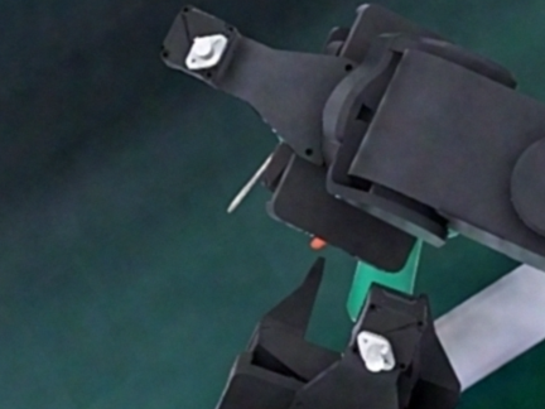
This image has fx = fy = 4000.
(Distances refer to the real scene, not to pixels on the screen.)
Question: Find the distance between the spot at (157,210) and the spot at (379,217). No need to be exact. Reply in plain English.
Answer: They're about 0.3 m apart.

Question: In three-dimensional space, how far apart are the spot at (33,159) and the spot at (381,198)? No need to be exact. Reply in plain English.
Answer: approx 0.4 m

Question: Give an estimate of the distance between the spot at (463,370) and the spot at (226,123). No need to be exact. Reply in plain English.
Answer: Straight line: 0.2 m.

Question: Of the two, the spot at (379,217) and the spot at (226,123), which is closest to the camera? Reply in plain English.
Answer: It's the spot at (379,217).

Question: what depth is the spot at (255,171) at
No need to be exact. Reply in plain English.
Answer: Maybe 2.0 m.

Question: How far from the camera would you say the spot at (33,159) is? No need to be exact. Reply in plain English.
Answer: I'd say 2.0 m.

